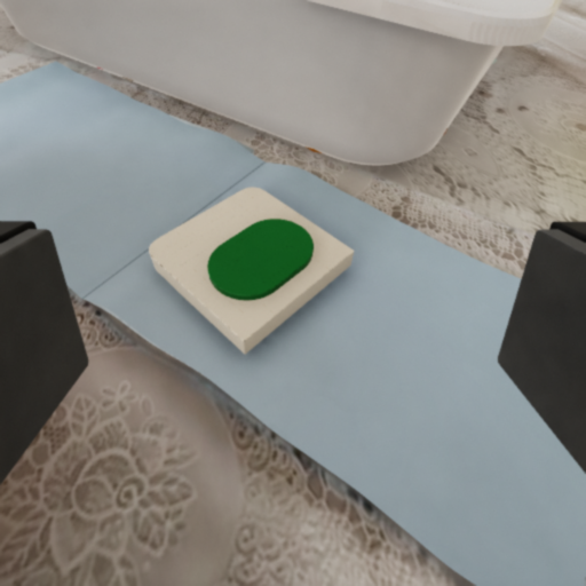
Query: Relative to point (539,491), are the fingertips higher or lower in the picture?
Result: higher
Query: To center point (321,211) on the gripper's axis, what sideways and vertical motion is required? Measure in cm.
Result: 1.6cm right / 2.1cm down
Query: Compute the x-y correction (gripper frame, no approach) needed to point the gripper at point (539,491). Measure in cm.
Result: 7.9cm right / 8.1cm down
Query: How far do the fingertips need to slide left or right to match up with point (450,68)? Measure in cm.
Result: 7.5cm right
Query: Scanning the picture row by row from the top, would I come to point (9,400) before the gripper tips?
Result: no
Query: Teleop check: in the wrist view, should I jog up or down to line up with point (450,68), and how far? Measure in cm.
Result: 4.3cm up
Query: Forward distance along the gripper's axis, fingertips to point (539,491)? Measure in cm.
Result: 2.0cm
